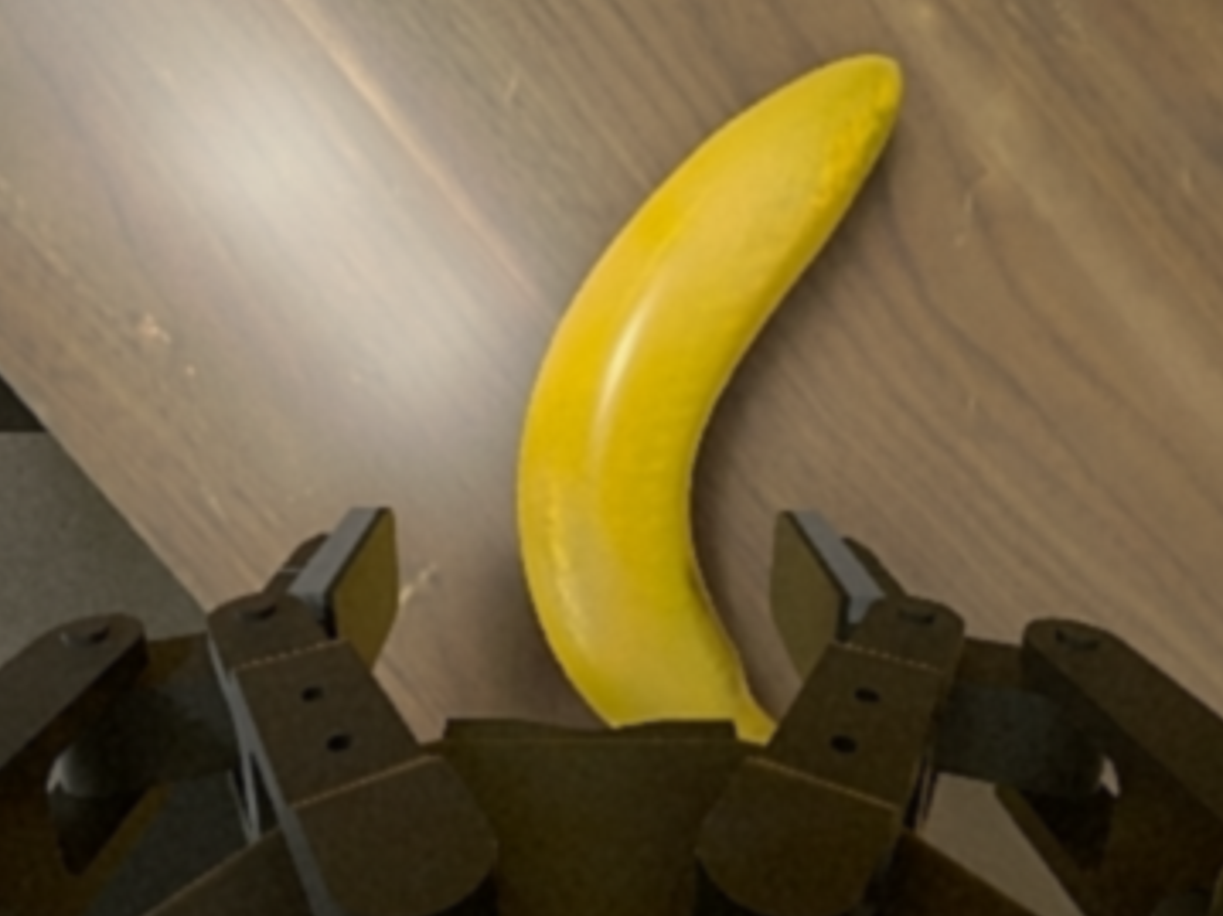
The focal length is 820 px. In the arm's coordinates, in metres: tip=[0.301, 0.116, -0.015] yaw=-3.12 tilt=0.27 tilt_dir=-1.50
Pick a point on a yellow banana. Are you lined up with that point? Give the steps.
Yellow banana: at (631, 611)
Where the gripper would land: (585, 547)
Error right in the image ≈ 0.009 m
Error up in the image ≈ -0.013 m
Image right, in the arm's axes = (cos(yaw), sin(yaw)) = (cos(-3.12), sin(-3.12)) = (-1.000, -0.022)
Image up, in the arm's axes = (-sin(yaw), cos(yaw)) = (0.022, -1.000)
Move = error right · image right + error up · image up = 0.009 · (-1.000, -0.022) + (-0.013) · (0.022, -1.000) = (-0.009, 0.013) m
New position = tip + move = (0.301, 0.116) + (-0.009, 0.013) = (0.292, 0.129) m
Distance to move = √((-0.009)² + 0.013²) = 0.016 m
Lined up (within 0.02 m)? 0.016 < 0.02, so yes
